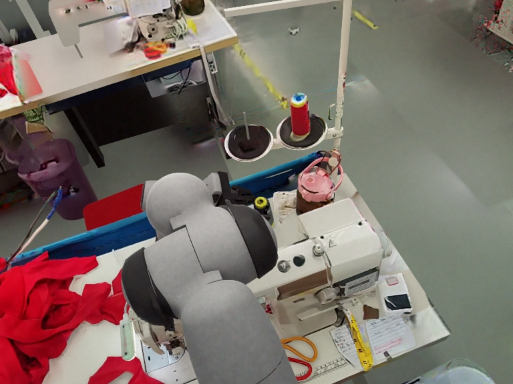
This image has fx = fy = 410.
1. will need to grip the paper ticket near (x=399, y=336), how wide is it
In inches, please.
4.0 inches
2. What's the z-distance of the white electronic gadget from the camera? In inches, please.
38.6 inches
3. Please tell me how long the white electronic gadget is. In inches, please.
3.8 inches
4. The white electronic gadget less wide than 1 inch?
nope
